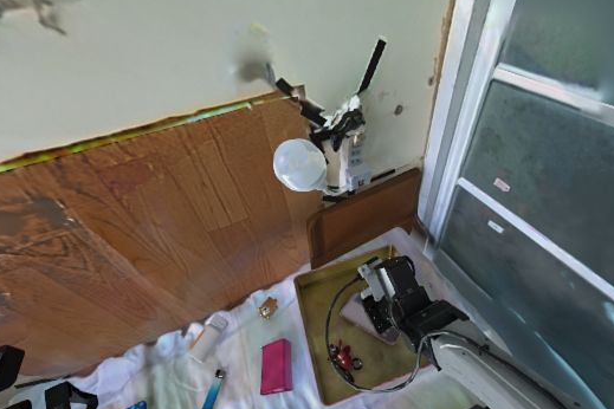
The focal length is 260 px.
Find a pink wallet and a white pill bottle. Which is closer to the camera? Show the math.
Pink wallet: pixel (269, 385), depth ~ 57.0 cm
White pill bottle: pixel (207, 335), depth ~ 64.3 cm
Compare the depths: 57.0 < 64.3
Closer: pink wallet
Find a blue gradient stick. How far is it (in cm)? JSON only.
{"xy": [221, 376], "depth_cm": 60.9}
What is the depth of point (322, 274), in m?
0.741
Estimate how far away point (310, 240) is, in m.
0.689
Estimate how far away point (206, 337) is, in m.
0.640
